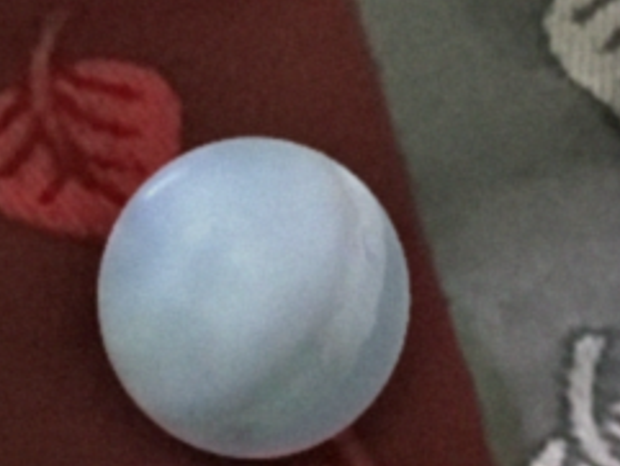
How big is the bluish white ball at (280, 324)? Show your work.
Actual span: about 5.7 cm
Opposite edges: (141, 185), (365, 409)
Span in the image = sqrt((365 - 141)^2 + (409 - 185)^2) = 317 px
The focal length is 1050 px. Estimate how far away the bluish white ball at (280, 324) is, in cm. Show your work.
Distance = focal length * actual span / span in the image = 1050 * 5.7 / 317 = 18.9 cm
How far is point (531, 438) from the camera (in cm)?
20.7
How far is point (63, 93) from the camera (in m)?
0.24
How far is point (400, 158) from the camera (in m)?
0.23
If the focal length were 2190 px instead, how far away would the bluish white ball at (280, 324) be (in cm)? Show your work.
Distance = focal length * actual span / span in the image = 2190 * 5.7 / 317 = 39.4 cm
